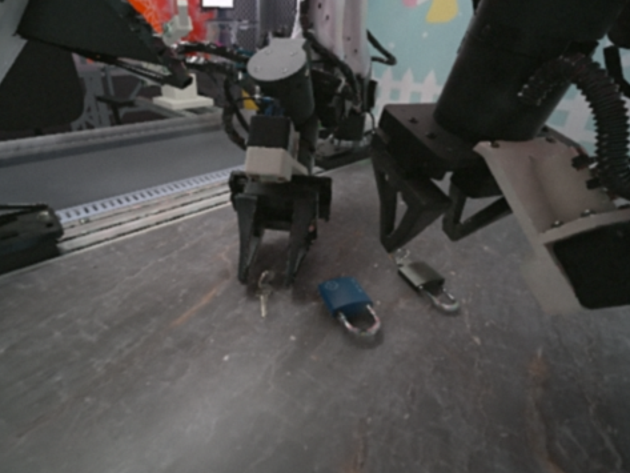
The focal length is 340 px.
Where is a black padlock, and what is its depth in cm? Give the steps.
Pixel: (421, 272)
Edges: (408, 263), (454, 310)
Size in pixels = √((454 − 408)² + (310 − 263)²) = 66 px
Actual size ≈ 5.9 cm
Depth = focal length × actual size / size in pixels = 340 × 5.9 / 66 = 30.4 cm
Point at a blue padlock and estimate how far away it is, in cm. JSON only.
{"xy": [334, 292], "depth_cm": 29.6}
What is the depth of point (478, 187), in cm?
19.1
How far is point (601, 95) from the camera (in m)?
0.130
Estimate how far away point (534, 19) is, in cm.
14.9
